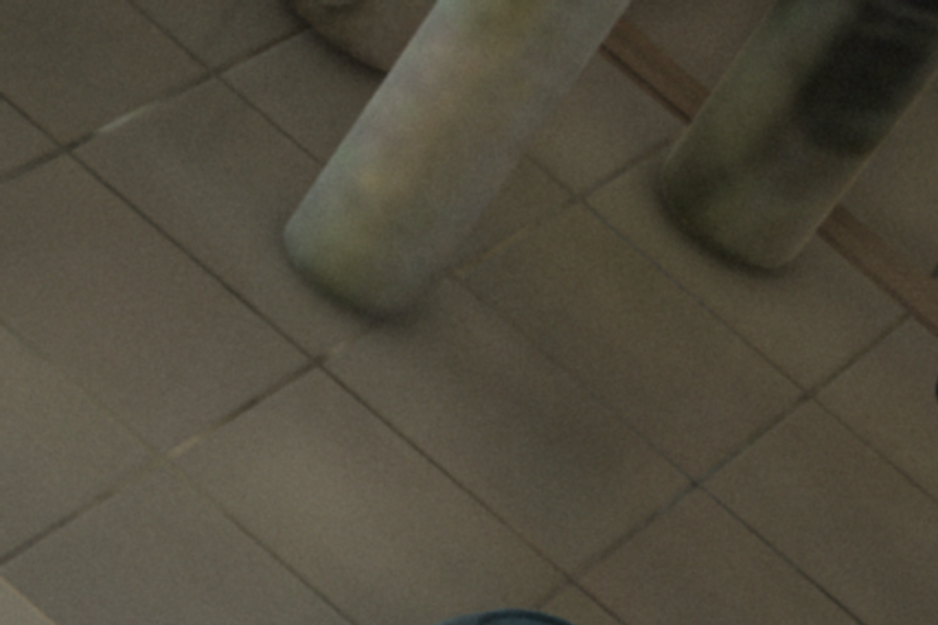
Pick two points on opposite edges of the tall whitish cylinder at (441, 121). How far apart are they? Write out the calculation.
Physical size ≈ 5.3 cm
Edge pixels: (383, 81), (511, 170)
Size in pixels = √((511 − 383)² + (170 − 81)²) = 156 px
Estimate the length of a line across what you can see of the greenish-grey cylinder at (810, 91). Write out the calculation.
Physical size ≈ 6.5 cm
Edge pixels: (746, 41), (880, 146)
Size in pixels = √((880 − 746)² + (146 − 41)²) = 170 px
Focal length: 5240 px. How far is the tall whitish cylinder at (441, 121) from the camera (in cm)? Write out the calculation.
Depth = focal length × physical size / size in pixels = 5240 × 5.3 / 156 = 178.0 cm
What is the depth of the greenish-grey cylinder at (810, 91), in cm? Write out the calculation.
Depth = focal length × physical size / size in pixels = 5240 × 6.5 / 170 = 200.4 cm
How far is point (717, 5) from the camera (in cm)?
207.3
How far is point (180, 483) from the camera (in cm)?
168.5
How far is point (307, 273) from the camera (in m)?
1.82
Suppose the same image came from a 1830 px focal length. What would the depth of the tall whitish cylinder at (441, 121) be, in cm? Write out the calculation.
Depth = focal length × physical size / size in pixels = 1830 × 5.3 / 156 = 62.2 cm
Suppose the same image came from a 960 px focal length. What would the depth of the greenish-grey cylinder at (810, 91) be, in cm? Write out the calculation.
Depth = focal length × physical size / size in pixels = 960 × 6.5 / 170 = 36.7 cm
